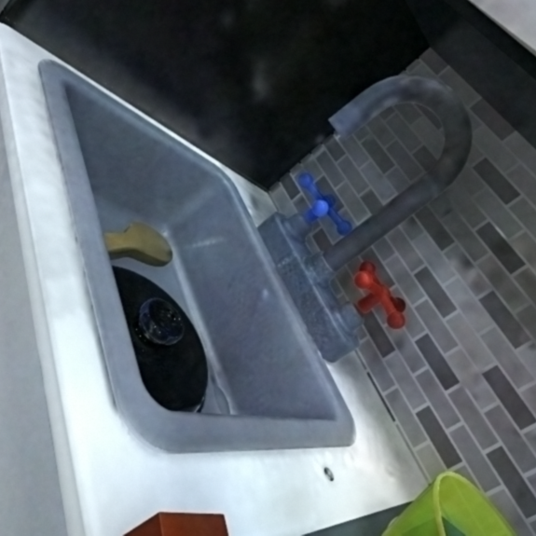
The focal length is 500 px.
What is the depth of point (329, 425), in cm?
29.0
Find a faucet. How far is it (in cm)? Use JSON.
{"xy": [433, 99], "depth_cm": 32.0}
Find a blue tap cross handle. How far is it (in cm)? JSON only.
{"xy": [321, 203], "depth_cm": 36.8}
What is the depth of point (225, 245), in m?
0.400
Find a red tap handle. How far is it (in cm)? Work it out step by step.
Pixel: (380, 292)
Opposite edges: (356, 274), (400, 328)
Span in pixels = sqrt((400 - 356)**2 + (328 - 274)**2) = 70 px
Real span ~ 4.6 cm
Distance from the camera = focal length * real span / span in pixels = 500 * 4.6 / 70 = 32.9 cm
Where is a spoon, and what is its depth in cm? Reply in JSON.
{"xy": [133, 246], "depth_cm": 37.3}
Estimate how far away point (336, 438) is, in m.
0.287
